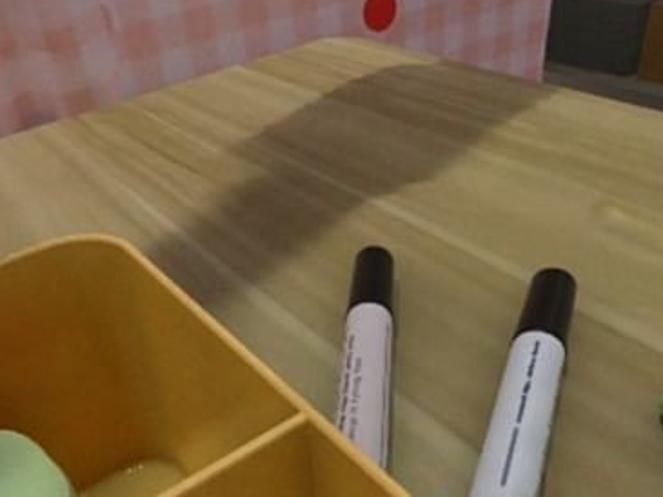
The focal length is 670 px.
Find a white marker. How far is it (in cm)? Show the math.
Position in the image: (524, 450)
Endpoints: (481, 452), (544, 464)
Apparent size = √((544 − 481)² + (464 − 452)²) = 64 px
True size ≈ 1.6 cm
Distance from the camera = focal length × true size ÷ apparent size = 670 × 1.6 ÷ 64 = 16.8 cm
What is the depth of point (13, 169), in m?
0.42
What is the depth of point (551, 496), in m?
0.18
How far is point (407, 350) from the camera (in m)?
0.24
